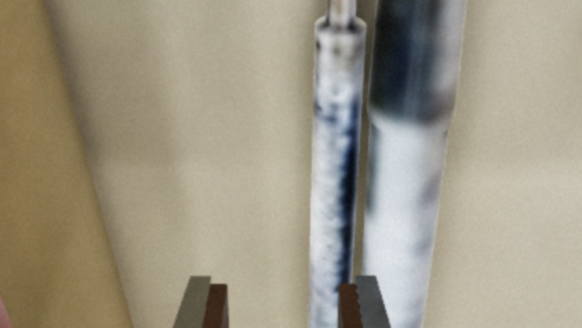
Okay, the surface at x=519, y=70 versus the surface at x=4, y=141: which one's closer to the camera? Return JSON.
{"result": "surface at x=4, y=141"}
Where along the depth axis is the pen at pixel x=349, y=44, counting from the camera (meters)? Return JSON.
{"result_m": 0.157}
Quick one: depth of the surface at x=264, y=11 (meters)? Return JSON.
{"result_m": 0.164}
